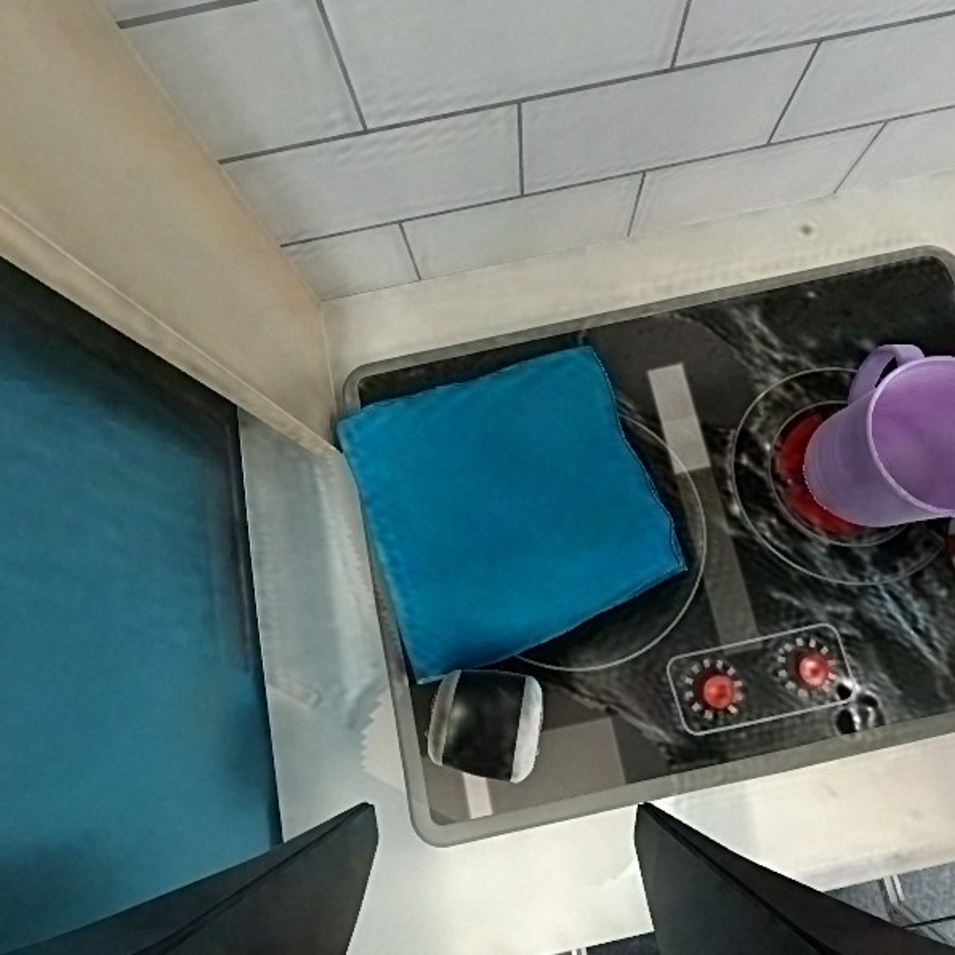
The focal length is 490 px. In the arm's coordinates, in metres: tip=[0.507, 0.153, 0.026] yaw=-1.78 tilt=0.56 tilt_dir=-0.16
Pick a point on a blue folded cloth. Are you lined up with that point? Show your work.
Blue folded cloth: at (483, 540)
Going straight down, the gripper lands at: (514, 754)
Error right in the image ~ -0.013 m
Error up in the image ~ 0.070 m
Image right, in the arm's axes = (cos(yaw), sin(yaw)) = (cos(-1.78), sin(-1.78)) = (-0.208, -0.978)
Image up, in the arm's axes = (-sin(yaw), cos(yaw)) = (0.978, -0.208)
Move = error right * image right + error up * image up = -0.013 * (-0.208, -0.978) + 0.070 * (0.978, -0.208) = (0.071, -0.002) m
Target = tip + move = (0.507, 0.153) + (0.071, -0.002) = (0.578, 0.151) m
Length of the move = sqrt(0.071**2 + (-0.002)**2) = 0.071 m
Lined up (within 0.02 m)? 0.071 >= 0.02, so no
